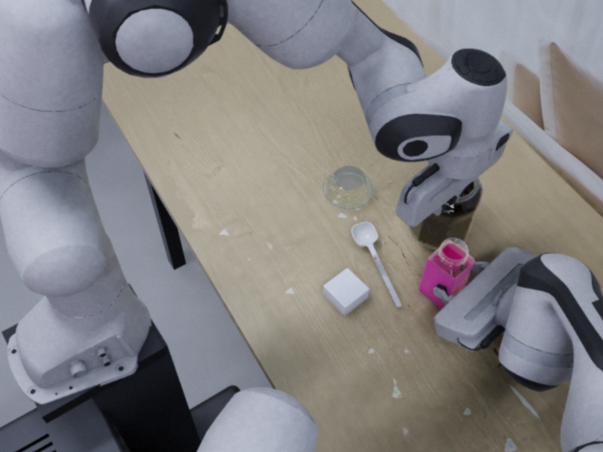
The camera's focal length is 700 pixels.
Operator: Give the depth of the white spoon at x=362, y=237 relative to the camera.
Robot: Looking through the camera, the white spoon at x=362, y=237 is about 1258 millimeters away.
Operator: What's the z-distance of the point at x=267, y=233 from the camera?
Robot: The distance between the lens and the point at x=267, y=233 is 1265 millimeters.
Operator: What is the direct line distance between the glass jar lid at x=353, y=186 and the white spoon at x=362, y=237?
Robot: Going straight from the glass jar lid at x=353, y=186 to the white spoon at x=362, y=237 covers 95 millimeters.
Operator: depth from camera for the point at x=448, y=126
Robot: By my estimate, the point at x=448, y=126 is 872 millimeters from the camera.
Operator: What's the depth of the glass jar lid at x=353, y=186 in this frame?
Robot: Seen from the camera, the glass jar lid at x=353, y=186 lies at a depth of 1273 millimeters.
Operator: I want to know how far the point at x=406, y=357 is from the point at x=227, y=422.
Robot: The distance separating the point at x=406, y=357 and the point at x=227, y=422 is roughly 526 millimeters.
Operator: So is the point at x=332, y=372 further from the camera than 500 millimeters, would you say? Answer yes or no.
Robot: yes
Operator: From the camera's point of view, is the point at x=260, y=312 or the point at x=227, y=422 farther away?
Robot: Between the point at x=227, y=422 and the point at x=260, y=312, the object deeper in the scene is the point at x=260, y=312.
